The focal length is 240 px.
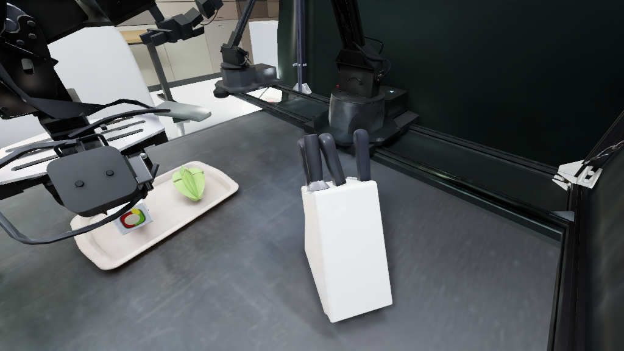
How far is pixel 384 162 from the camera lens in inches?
20.67

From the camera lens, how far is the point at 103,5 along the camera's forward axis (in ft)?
0.588

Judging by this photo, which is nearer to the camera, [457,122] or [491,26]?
[491,26]

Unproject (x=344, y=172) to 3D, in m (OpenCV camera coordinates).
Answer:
(0.067, -0.007, 0.493)

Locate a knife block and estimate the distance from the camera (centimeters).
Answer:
(347, 218), 24.1 centimeters

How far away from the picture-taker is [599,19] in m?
0.366

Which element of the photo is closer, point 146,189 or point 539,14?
point 146,189

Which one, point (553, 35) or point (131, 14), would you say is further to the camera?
point (553, 35)

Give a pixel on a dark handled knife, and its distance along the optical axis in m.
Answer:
[358,139], 0.251 m

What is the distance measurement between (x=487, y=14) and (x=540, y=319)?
516mm

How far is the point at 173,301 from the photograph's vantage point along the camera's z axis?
0.282 metres

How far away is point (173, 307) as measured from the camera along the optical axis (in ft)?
0.909

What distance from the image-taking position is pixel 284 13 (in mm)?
902

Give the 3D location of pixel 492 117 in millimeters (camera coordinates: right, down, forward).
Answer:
(387, -123, 515)

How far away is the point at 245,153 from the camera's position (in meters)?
0.549

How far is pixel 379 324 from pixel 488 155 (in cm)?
47.2

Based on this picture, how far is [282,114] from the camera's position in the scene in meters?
0.718

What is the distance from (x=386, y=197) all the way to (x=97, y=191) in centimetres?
38.9

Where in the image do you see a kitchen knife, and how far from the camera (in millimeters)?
(339, 177), 246 millimeters

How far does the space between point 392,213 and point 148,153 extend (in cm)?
53.7
